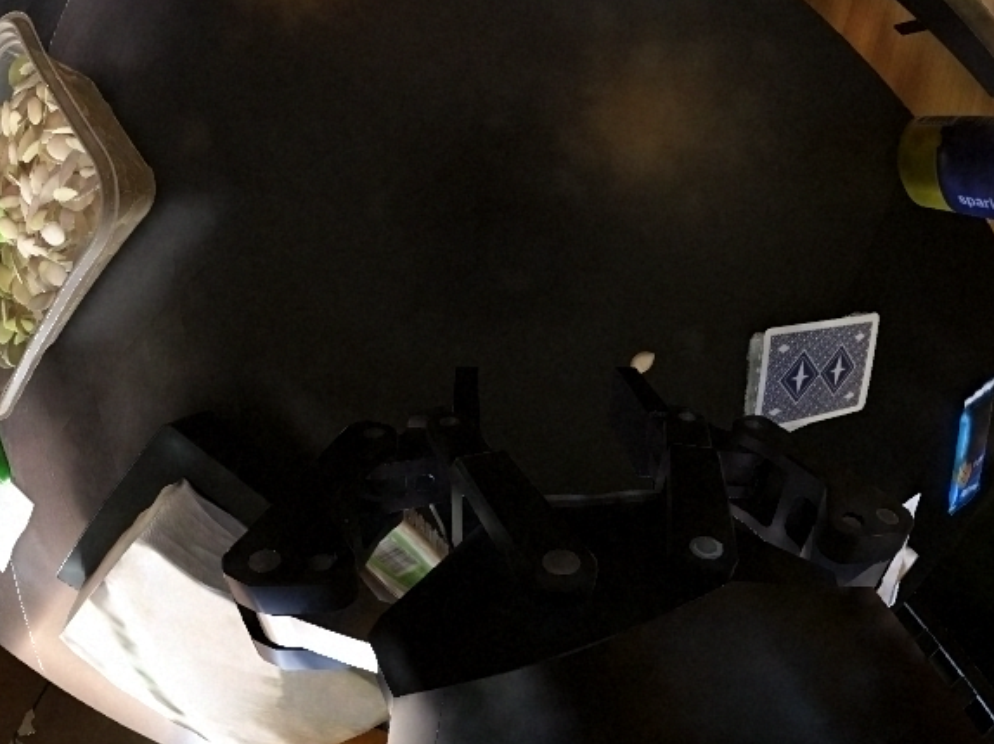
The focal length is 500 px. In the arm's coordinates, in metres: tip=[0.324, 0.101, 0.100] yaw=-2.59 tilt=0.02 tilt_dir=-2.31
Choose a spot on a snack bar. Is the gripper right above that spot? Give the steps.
Snack bar: at (972, 412)
Going straight down, the gripper lands at: (522, 332)
Gap right in the image: about 0.383 m
Gap up in the image: about -0.069 m
Image right, in the arm's axes = (cos(yaw), sin(yaw)) = (cos(-2.59), sin(-2.59)) = (-0.852, -0.524)
Image up, in the arm's axes = (-sin(yaw), cos(yaw)) = (0.524, -0.852)
Move = gap right * image right + gap up * image up = 0.383 * (-0.852, -0.524) + (-0.069) * (0.524, -0.852) = (-0.362, -0.142) m
New position = tip + move = (0.324, 0.101) + (-0.362, -0.142) = (-0.038, -0.041) m
Length of the move = sqrt((-0.362)^2 + (-0.142)^2) = 0.389 m
Lined up (within 0.02 m)? 0.389 >= 0.02, so no
